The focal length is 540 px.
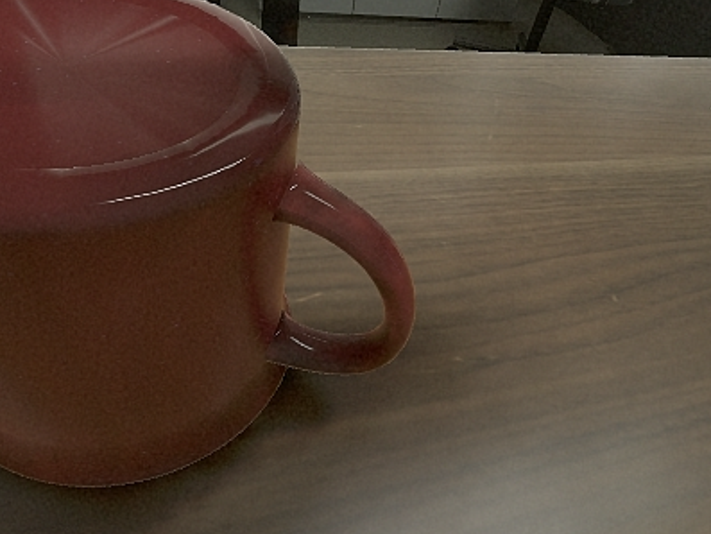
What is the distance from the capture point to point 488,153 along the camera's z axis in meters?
0.247

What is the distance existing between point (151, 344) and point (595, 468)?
11.9 cm

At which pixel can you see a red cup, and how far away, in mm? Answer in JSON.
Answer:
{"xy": [45, 147], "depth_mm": 82}

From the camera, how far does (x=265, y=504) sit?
0.416ft

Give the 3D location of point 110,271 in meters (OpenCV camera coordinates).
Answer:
(-0.036, 0.001, 0.081)

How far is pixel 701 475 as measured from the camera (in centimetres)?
14.8

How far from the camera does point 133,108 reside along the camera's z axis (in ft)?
0.303

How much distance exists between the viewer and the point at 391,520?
0.420 ft

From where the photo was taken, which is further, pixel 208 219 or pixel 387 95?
pixel 387 95

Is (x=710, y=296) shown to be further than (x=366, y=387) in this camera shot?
Yes

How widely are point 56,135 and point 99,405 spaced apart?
0.167ft

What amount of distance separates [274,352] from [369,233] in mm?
46

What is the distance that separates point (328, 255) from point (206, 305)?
9.1 cm

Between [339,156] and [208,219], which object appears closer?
[208,219]

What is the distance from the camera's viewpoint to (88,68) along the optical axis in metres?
0.099

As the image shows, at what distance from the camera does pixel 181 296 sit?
92 mm

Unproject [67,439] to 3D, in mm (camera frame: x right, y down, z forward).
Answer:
(-59, 36, 113)

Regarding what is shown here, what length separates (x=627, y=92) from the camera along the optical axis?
314 millimetres
